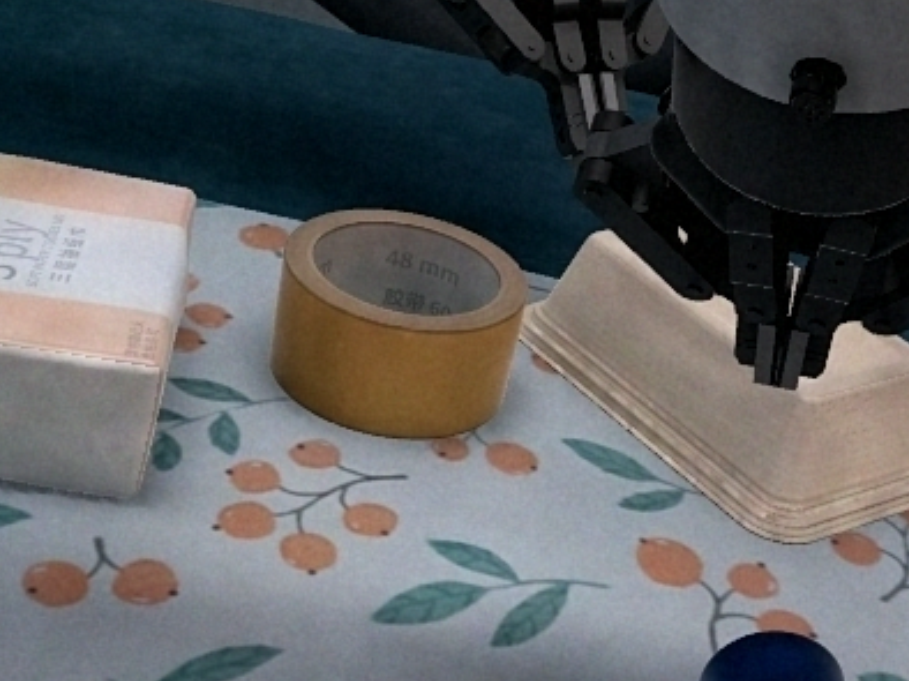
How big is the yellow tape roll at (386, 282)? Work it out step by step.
Real size ≈ 9.5 cm
Edge pixels: (276, 307), (516, 343)
Apparent size = √((516 − 276)² + (343 − 307)²) = 243 px
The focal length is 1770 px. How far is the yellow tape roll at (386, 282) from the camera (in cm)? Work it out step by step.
Distance from the camera = focal length × real size ÷ apparent size = 1770 × 9.5 ÷ 243 = 69.2 cm
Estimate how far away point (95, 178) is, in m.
0.696
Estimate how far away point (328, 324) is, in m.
0.670
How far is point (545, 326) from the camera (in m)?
0.771
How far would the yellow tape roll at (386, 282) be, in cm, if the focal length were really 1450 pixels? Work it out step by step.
Distance from the camera = focal length × real size ÷ apparent size = 1450 × 9.5 ÷ 243 = 56.7 cm
